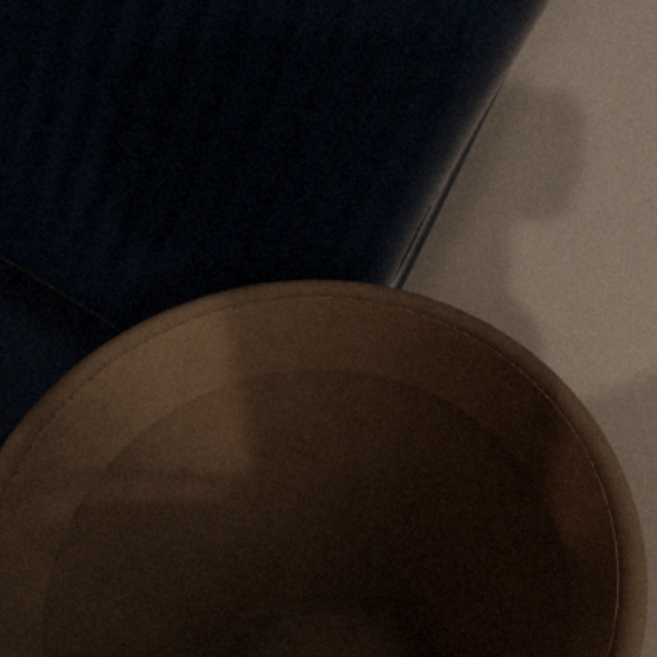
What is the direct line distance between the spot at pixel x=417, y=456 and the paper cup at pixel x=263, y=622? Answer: approximately 69 mm
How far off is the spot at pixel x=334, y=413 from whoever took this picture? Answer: approximately 134 mm
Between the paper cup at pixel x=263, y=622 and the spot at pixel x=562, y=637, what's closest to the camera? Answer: the spot at pixel x=562, y=637
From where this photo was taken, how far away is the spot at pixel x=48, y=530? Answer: approximately 104 mm
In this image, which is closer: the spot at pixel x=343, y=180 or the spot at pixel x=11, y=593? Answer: the spot at pixel x=11, y=593
